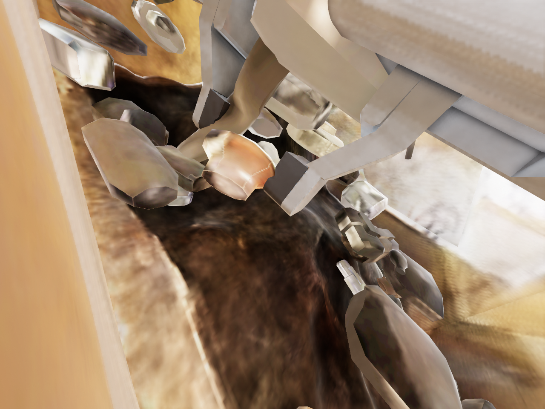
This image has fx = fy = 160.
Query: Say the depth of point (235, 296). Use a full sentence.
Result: Point (235, 296) has a depth from the camera of 9 centimeters.
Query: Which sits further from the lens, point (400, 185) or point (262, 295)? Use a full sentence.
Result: Ranking point (262, 295) and point (400, 185) by depth, the farther comes out as point (400, 185).
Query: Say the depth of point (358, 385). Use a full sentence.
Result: Point (358, 385) sits 11 centimeters from the camera.
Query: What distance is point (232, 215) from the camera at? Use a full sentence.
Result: Seen from the camera, point (232, 215) lies at a depth of 14 centimeters.
